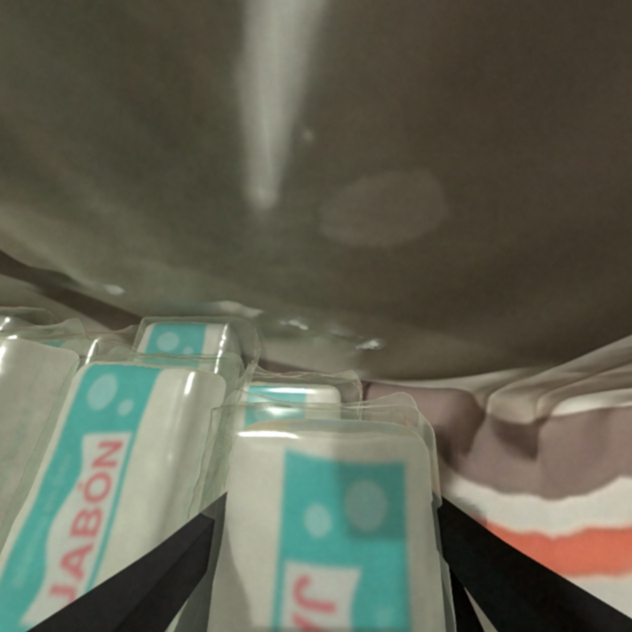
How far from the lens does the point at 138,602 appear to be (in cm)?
3.1

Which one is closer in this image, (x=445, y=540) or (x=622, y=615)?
(x=622, y=615)

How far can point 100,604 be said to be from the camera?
31 millimetres

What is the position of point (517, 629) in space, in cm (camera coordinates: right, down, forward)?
(3.0, 5.0, 2.6)

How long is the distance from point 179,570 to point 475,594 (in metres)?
0.055

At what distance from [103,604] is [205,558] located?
2.2 cm

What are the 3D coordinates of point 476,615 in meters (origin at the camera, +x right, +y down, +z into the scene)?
(0.036, 0.074, 0.042)

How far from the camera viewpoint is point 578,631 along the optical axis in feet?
0.071

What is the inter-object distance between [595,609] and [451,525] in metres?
0.022

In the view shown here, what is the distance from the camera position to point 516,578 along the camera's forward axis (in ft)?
0.096

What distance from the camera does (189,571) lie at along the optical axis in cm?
4.2

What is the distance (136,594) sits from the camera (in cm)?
3.2

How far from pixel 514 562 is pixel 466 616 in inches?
1.14

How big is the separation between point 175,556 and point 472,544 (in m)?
0.056

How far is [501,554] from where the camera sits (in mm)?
34

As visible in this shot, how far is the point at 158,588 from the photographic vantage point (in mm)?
34

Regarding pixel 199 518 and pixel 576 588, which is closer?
pixel 576 588

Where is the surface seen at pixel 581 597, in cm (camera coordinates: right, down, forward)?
(3.8, 4.4, 2.6)

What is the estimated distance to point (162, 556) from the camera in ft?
0.132

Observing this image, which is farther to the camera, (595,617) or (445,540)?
(445,540)
